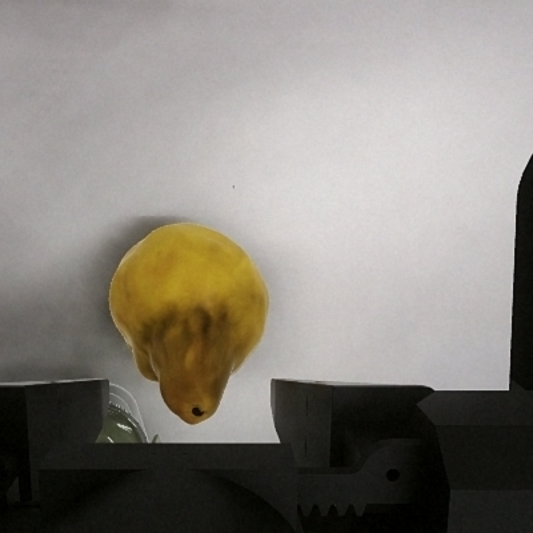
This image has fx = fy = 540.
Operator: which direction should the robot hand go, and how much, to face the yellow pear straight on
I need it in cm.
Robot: You'd go 0.1 centimetres right and 4.0 centimetres up.
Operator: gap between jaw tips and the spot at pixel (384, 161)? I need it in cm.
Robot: 14.6 centimetres in a straight line.
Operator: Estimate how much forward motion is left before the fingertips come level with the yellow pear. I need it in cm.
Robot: About 1.6 centimetres, forward only.
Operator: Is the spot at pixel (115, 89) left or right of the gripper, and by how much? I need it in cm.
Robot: Approximately 3.7 centimetres left.
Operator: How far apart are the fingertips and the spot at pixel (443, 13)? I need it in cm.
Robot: Approximately 20.3 centimetres.
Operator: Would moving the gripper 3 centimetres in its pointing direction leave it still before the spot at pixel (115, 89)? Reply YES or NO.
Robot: YES
